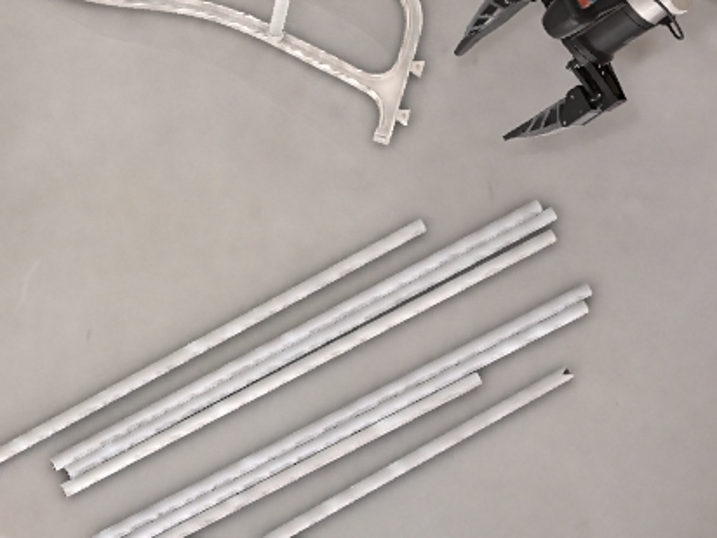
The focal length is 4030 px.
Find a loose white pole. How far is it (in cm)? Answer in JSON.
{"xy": [350, 338], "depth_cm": 355.2}
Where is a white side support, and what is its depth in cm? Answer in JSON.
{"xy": [385, 89], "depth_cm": 362.1}
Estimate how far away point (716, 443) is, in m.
3.55
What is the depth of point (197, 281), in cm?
357.3
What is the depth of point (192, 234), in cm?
358.5
